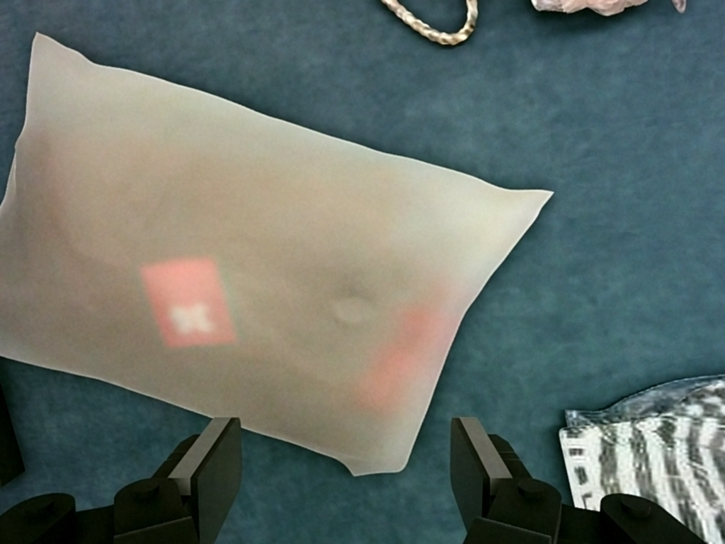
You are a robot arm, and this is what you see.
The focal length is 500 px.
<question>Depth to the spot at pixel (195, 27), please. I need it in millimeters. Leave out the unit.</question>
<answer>356</answer>
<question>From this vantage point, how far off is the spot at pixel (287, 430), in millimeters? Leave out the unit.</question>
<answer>343</answer>
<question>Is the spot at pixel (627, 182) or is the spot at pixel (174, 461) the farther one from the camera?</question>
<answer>spot at pixel (627, 182)</answer>
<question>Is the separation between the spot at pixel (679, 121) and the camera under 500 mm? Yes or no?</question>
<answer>yes</answer>
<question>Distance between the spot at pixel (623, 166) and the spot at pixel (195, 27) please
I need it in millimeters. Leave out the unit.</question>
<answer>320</answer>
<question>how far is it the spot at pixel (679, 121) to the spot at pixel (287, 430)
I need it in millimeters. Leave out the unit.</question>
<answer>347</answer>
